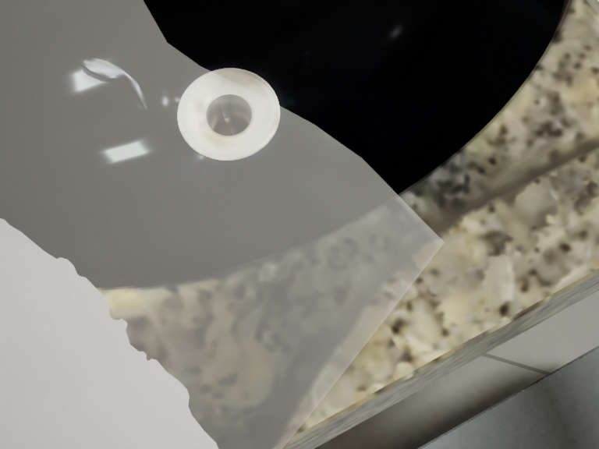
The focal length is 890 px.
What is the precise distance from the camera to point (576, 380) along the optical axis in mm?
782

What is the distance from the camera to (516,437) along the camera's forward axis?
76.7 cm

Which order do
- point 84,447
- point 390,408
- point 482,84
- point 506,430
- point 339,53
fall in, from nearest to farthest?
1. point 84,447
2. point 482,84
3. point 339,53
4. point 506,430
5. point 390,408

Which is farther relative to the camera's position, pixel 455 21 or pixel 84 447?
pixel 455 21

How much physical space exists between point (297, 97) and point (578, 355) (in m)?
0.805

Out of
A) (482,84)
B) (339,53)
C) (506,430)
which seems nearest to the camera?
(482,84)

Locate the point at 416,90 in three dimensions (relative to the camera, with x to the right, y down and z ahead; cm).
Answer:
(6.6, -7.5, 49.5)

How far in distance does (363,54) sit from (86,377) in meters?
0.272

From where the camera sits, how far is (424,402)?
3.834 ft

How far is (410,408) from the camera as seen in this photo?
45.91 inches

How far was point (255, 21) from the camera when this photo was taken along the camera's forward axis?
53.0 cm

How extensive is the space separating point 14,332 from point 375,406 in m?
0.145

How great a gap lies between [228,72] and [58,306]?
22.9cm

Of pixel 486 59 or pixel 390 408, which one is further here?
pixel 390 408

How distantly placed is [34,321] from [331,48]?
0.865 feet

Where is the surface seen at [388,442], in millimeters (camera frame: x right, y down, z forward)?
(115, 283, 1152)

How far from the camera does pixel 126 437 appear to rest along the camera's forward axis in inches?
12.63

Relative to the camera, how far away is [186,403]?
32.5 centimetres

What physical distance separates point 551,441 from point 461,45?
41.8cm

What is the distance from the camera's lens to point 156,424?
322 millimetres

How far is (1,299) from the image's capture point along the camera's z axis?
0.339m

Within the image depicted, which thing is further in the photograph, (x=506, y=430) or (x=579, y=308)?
(x=579, y=308)

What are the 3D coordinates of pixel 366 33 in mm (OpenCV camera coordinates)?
(39, -112, 520)
